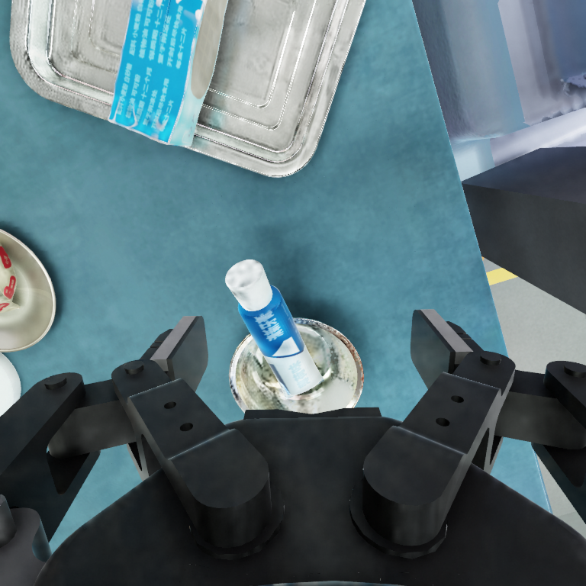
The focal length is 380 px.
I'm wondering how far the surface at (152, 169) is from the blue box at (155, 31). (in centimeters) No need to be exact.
12 cm
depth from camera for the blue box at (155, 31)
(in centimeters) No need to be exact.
I'd estimate 24 cm.
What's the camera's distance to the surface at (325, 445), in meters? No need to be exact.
Somewhere near 0.07 m.
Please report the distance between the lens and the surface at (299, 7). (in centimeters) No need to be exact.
The camera is 29 cm from the surface at (299, 7).
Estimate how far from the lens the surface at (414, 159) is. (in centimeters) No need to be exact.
Around 33 cm.
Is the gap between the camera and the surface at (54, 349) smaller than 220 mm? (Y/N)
N.
